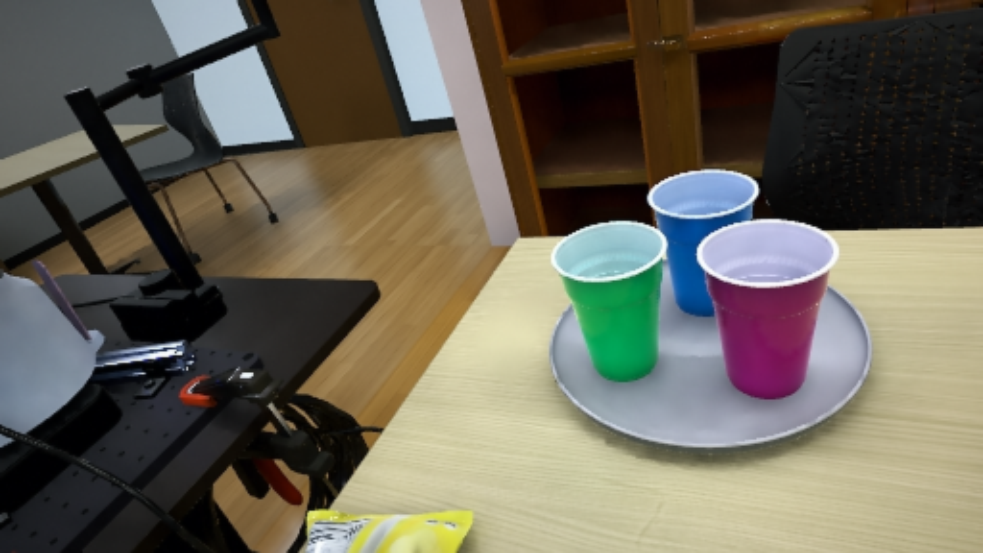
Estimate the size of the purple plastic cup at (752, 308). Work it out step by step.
Physical size ≈ 13.3 cm
Opposite edges: (732, 383), (777, 218)
Size in the image = √((777 − 732)² + (383 − 218)²) = 171 px
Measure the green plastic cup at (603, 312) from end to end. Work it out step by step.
Physical size ≈ 13.2 cm
Opposite edges: (599, 374), (611, 222)
Size in the image = √((611 − 599)² + (374 − 222)²) = 152 px
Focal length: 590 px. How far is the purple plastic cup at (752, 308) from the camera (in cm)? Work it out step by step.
Distance = focal length × physical size / size in the image = 590 × 13.3 / 171 = 45.9 cm
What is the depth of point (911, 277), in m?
0.551
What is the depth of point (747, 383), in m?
0.459
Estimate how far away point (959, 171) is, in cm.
80.1
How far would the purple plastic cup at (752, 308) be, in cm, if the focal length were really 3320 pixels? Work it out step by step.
Distance = focal length × physical size / size in the image = 3320 × 13.3 / 171 = 258.2 cm
